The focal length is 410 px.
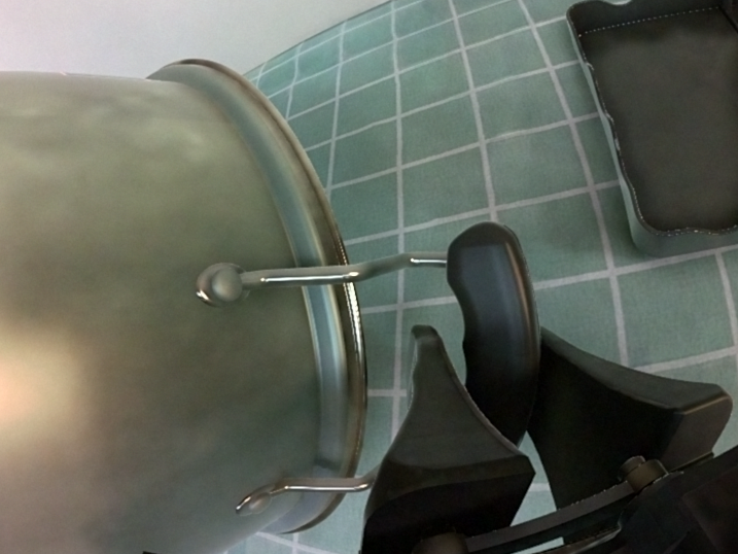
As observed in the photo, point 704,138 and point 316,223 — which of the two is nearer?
point 316,223

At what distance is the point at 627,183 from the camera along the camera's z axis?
131mm

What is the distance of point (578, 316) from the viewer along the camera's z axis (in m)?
0.15

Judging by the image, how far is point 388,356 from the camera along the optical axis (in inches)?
7.15

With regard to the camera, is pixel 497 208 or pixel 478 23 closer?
pixel 497 208

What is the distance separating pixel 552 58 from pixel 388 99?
10.6 centimetres

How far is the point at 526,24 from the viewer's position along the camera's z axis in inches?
7.99

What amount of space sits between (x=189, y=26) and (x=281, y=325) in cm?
36.8

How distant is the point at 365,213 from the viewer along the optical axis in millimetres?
218

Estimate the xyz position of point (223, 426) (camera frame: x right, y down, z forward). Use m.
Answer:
(-0.031, 0.034, 0.083)

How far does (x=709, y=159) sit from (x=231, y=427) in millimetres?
200

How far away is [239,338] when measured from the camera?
8.7 centimetres

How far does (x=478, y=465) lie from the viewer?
0.05 m

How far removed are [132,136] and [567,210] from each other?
0.16 m

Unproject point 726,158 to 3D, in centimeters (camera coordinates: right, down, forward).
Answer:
(15.5, -4.4, 12.4)

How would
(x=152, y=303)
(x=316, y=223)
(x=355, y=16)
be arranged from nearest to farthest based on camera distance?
(x=152, y=303), (x=316, y=223), (x=355, y=16)

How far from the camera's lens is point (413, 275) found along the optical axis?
0.19 meters
